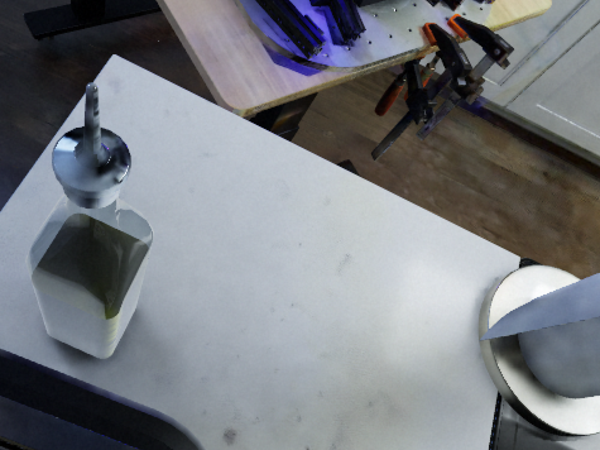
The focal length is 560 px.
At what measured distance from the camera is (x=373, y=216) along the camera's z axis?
0.583m

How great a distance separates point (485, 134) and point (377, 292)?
1624 mm

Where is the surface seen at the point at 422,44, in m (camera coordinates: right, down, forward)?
(0.181, -0.268, 0.850)

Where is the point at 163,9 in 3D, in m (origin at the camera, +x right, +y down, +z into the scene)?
(-0.185, -0.291, 0.747)

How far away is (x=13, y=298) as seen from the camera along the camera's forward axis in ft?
1.423

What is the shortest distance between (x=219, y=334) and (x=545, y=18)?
153.6 centimetres

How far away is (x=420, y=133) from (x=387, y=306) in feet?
1.972

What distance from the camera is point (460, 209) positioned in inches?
72.45

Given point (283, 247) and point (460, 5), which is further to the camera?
point (460, 5)

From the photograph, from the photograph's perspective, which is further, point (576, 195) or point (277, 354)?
point (576, 195)

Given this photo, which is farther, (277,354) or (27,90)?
(27,90)

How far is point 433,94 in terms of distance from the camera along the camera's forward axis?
34.34 inches

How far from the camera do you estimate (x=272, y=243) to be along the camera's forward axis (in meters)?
0.532

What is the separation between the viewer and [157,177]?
1.705 feet

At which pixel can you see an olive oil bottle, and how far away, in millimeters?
(75, 273), 284 millimeters

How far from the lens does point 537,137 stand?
2.040 meters

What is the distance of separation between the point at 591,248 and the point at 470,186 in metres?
0.470

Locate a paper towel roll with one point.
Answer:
(599,319)

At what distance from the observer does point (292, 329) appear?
1.650 ft
